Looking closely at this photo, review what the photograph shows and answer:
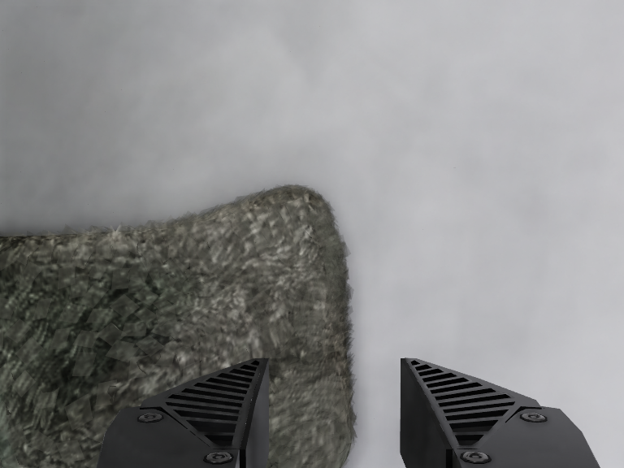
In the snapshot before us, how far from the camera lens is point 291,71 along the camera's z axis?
0.231m

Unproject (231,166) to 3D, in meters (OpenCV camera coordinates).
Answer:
(-0.027, -0.023, 0.233)

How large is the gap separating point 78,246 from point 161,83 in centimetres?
6.1

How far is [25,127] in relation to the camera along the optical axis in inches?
9.15

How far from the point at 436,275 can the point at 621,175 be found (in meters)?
0.071

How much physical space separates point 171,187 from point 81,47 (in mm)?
55

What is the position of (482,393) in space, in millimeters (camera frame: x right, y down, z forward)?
(41, 38, 165)

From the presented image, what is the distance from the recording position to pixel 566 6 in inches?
9.06

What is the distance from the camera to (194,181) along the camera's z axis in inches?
9.20

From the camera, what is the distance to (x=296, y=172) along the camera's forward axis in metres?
0.234

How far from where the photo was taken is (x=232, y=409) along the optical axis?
5.94 inches

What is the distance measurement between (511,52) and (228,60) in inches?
3.73

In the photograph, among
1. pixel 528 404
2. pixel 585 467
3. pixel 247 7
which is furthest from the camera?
pixel 247 7

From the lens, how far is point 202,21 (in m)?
0.230

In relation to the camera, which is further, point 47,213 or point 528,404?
point 47,213

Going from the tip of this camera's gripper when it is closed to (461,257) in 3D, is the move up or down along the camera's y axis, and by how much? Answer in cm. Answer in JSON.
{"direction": "up", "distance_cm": 4.0}

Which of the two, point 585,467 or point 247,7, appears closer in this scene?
point 585,467

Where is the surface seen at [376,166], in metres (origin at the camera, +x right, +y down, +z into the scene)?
(0.022, -0.023, 0.234)

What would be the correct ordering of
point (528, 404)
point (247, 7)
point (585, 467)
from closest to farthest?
1. point (585, 467)
2. point (528, 404)
3. point (247, 7)

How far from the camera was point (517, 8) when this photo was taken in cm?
23.0

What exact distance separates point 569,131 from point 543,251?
0.041 metres

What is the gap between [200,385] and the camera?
170 mm

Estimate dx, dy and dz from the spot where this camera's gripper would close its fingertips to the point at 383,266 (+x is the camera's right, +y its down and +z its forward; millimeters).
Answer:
(18, -37, 42)

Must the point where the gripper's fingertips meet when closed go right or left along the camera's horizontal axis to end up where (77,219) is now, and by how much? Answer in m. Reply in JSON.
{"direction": "left", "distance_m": 0.086}

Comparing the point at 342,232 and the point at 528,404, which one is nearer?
the point at 528,404

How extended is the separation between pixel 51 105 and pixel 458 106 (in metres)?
0.137

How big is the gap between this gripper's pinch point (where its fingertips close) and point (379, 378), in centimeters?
4.7
